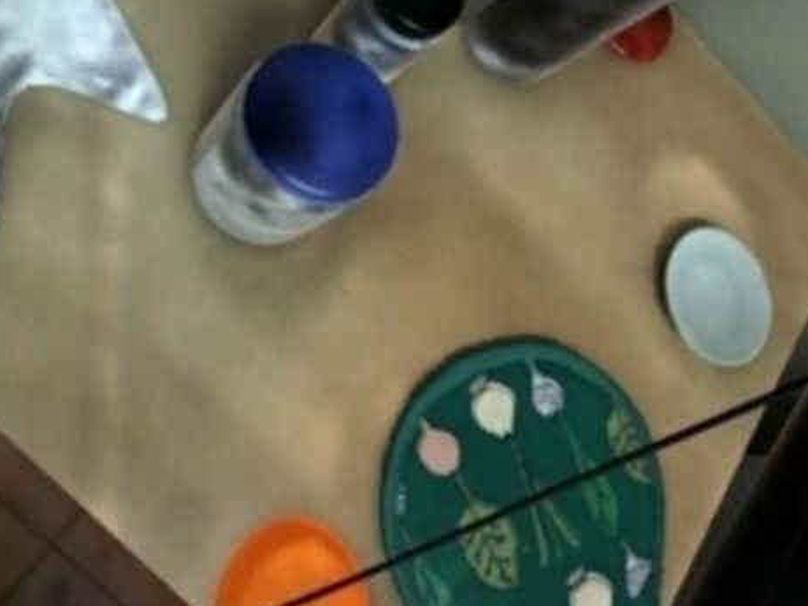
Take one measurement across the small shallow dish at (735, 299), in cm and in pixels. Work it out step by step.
Real size ≈ 9.2 cm
Edge pixels: (718, 230), (718, 363)
Size in the image = 363 − 230 = 133 px
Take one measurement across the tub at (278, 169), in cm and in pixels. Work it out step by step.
Real size ≈ 7.6 cm
Edge pixels: (235, 87), (352, 205)
Size in the image = √((352 − 235)² + (205 − 87)²) = 166 px
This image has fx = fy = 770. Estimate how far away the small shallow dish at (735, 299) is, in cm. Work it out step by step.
Distance from the camera = focal length × real size / size in the image = 770 × 9.2 / 133 = 53.3 cm
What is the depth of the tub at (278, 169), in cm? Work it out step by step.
Distance from the camera = focal length × real size / size in the image = 770 × 7.6 / 166 = 35.3 cm
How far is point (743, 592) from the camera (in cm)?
16.4
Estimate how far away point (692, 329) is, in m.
0.52
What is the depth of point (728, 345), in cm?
52.1
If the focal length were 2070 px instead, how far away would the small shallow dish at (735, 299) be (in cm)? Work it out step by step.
Distance from the camera = focal length × real size / size in the image = 2070 × 9.2 / 133 = 143.2 cm
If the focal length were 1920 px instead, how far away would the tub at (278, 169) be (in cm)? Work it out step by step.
Distance from the camera = focal length × real size / size in the image = 1920 × 7.6 / 166 = 87.9 cm
